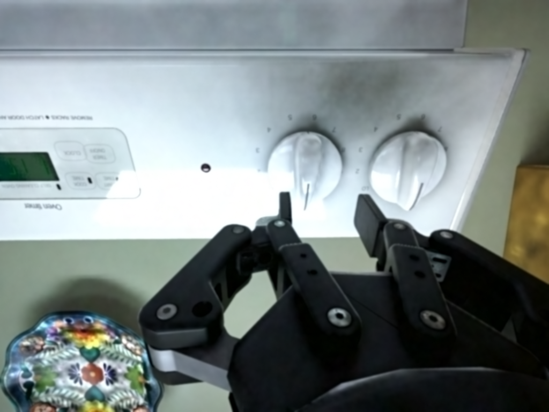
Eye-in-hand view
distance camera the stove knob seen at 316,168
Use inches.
6.6 inches
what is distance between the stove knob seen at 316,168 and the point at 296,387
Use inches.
5.0 inches
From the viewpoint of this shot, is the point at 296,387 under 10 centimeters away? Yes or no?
Yes
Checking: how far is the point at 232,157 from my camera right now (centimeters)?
19.0 centimeters
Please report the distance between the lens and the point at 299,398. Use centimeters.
5.9 centimeters
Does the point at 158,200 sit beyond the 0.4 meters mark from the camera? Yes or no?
No
